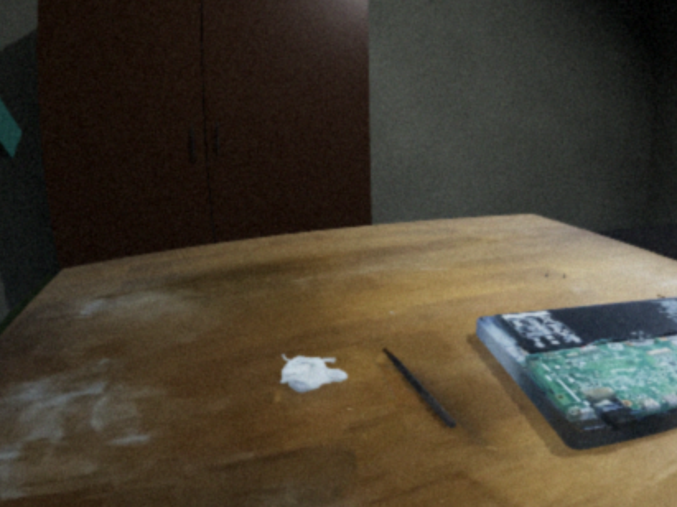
Prompt: What's the distance to point (340, 180) from the camera position (feet)?
Response: Around 6.8 feet.

Prompt: Quick one: depth of the open laptop at pixel (666, 400) (feet)?
Response: Roughly 1.0 feet from the viewpoint.

Prompt: Which is the far one, point (326, 226) or the black battery at pixel (539, 339)?
Response: Point (326, 226) is more distant.

Prompt: I want the one farther from the camera, the white crumpled cloth at pixel (310, 369) or point (73, 224).
Response: Point (73, 224) is farther.

Prompt: Tell me the distance from the camera to point (295, 147). Give it in feet.
Response: Its depth is about 6.6 feet.

Prompt: Compare the depth of point (539, 354) and point (290, 142). Which is farther?
Response: Point (290, 142), by depth.

Prompt: Work out how far the open laptop at pixel (666, 400) is from point (326, 226). Give it in feet.
Response: Somewhere around 6.1 feet.

Prompt: Estimate how far from the lens point (186, 185) is. Give it in feet.
Response: It's about 6.3 feet away.

